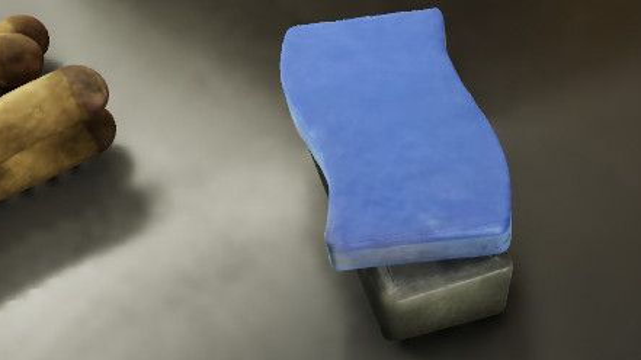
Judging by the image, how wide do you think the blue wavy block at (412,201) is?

Roughly 66 millimeters.

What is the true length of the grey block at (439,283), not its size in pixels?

Roughly 52 millimeters.

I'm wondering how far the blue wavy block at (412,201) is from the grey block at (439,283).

Roughly 32 millimeters.

